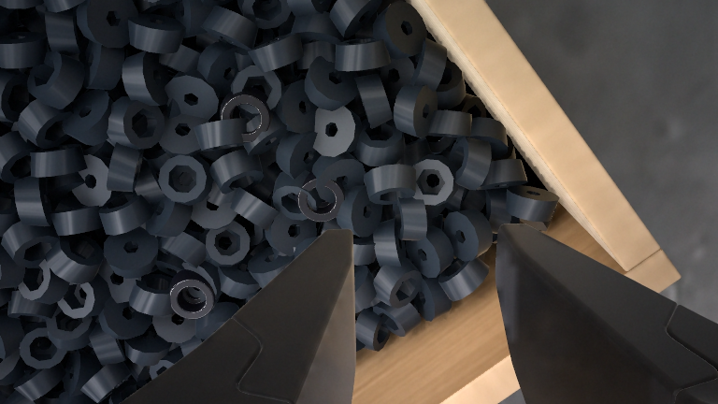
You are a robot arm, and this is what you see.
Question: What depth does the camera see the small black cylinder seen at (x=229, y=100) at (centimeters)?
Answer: 19.6 centimeters

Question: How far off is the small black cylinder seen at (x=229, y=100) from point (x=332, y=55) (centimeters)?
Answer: 3.2 centimeters

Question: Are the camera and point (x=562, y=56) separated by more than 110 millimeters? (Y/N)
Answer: Y

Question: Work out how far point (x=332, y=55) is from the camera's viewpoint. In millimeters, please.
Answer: 202 millimeters

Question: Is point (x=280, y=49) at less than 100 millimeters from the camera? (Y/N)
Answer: N

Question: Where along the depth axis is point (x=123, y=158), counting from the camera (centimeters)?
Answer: 19.5 centimeters

